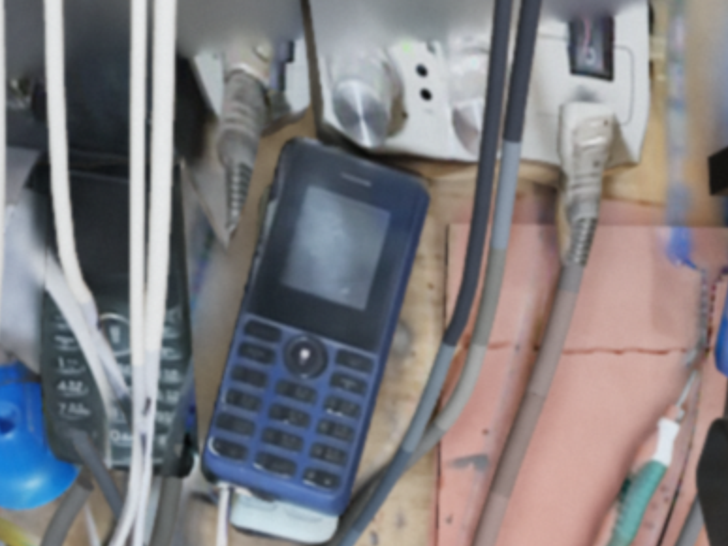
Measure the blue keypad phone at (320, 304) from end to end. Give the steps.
True span ~ 12.1 cm
Endpoints: (268, 502), (361, 154)
Span in the image = sqrt((361 - 268)**2 + (502 - 154)**2) = 360 px
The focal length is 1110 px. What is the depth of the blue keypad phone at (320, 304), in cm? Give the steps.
Depth = focal length * true span / span in the image = 1110 * 12.1 / 360 = 37.3 cm
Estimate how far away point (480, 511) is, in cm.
38.8
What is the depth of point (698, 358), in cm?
40.4
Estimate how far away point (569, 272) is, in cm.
38.5
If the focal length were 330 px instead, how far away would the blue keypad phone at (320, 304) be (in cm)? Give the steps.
Depth = focal length * true span / span in the image = 330 * 12.1 / 360 = 11.1 cm
